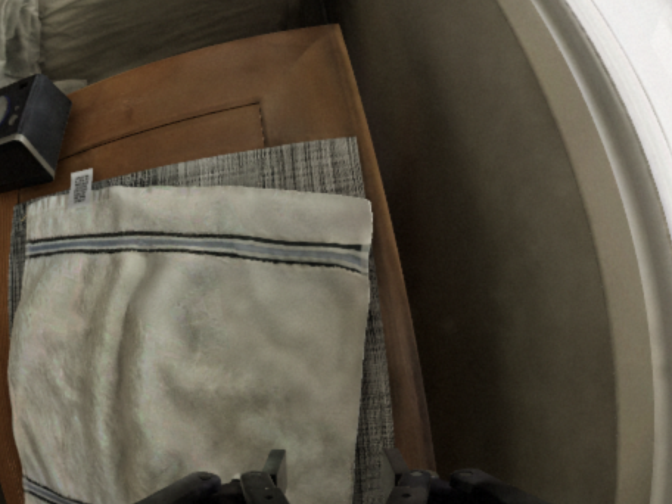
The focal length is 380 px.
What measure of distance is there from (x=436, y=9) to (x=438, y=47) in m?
0.037

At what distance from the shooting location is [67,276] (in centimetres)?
25.4

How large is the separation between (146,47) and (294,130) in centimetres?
46.1

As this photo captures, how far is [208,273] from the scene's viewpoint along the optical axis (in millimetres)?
260

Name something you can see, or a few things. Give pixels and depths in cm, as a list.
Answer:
- grey woven placemat (314, 162): 28.1 cm

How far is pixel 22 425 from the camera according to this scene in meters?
0.227

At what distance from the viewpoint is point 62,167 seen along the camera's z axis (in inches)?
11.24

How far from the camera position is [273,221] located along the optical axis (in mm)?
265

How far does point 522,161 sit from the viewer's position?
218 mm

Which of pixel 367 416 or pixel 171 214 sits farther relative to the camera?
pixel 171 214

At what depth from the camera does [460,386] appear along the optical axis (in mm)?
397

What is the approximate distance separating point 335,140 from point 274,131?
49mm

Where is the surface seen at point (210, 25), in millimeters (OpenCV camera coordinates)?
(-207, -384, 538)

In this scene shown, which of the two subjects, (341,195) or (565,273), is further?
(341,195)

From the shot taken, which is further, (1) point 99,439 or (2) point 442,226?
(2) point 442,226

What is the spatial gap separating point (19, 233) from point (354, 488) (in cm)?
36.5

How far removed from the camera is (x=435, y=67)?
324mm

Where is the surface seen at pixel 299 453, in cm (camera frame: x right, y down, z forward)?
(-2.4, 13.6, 23.1)
